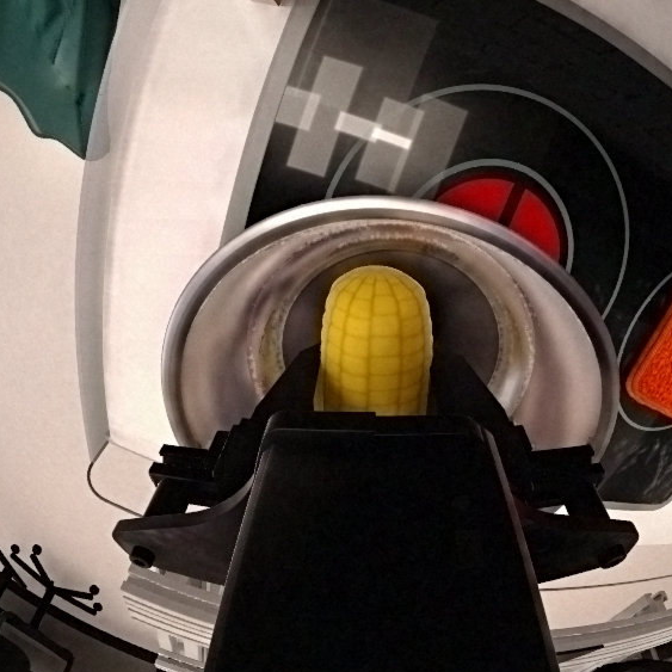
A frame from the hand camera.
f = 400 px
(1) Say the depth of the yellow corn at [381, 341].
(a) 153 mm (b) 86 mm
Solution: (b)
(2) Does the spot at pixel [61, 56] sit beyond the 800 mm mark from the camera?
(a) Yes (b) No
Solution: (b)
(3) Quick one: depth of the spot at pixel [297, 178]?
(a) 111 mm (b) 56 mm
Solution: (a)
